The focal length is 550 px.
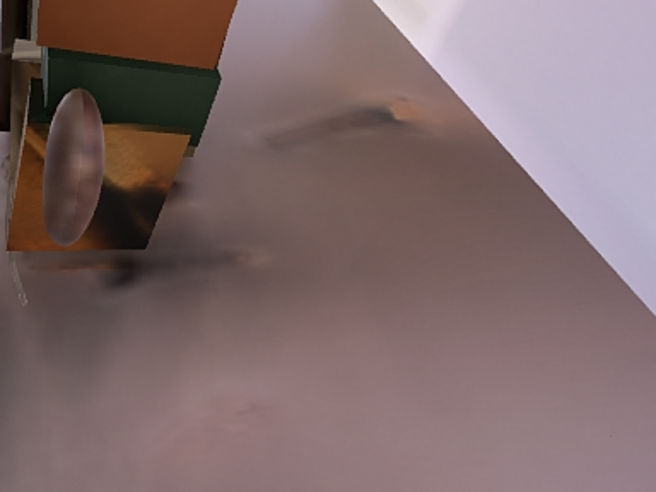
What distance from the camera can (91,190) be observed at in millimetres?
856

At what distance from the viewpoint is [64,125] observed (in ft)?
2.64

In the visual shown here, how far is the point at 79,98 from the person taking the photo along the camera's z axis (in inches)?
32.74

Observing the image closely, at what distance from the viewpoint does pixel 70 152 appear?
0.79 m

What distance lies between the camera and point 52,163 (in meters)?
0.83
